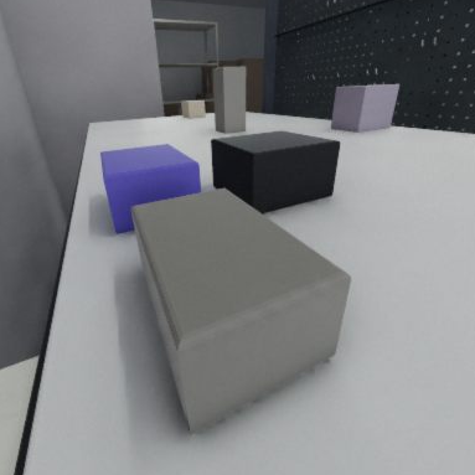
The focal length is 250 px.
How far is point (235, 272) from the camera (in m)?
0.072
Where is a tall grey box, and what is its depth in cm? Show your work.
Pixel: (231, 114)
Opposite edges: (214, 100), (245, 100)
Size in pixels = 245 - 214 = 31 px
Actual size ≈ 6.4 cm
Depth = focal length * actual size / size in pixels = 250 * 6.4 / 31 = 51.6 cm
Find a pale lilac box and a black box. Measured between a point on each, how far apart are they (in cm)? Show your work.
Pale lilac box: at (375, 114), depth ≈ 47.4 cm
Black box: at (269, 185), depth ≈ 17.5 cm
Gap across the image ≈ 30.2 cm
Depth gap = 47.4 - 17.5 = 29.9 cm
Straight-line distance = sqrt(gap across the image^2 + depth gap^2) = sqrt(30.2^2 + 29.9^2) = 42.5 cm
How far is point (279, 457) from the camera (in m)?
0.062
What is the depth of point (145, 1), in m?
1.035
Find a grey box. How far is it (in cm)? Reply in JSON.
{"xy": [208, 273], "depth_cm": 7.2}
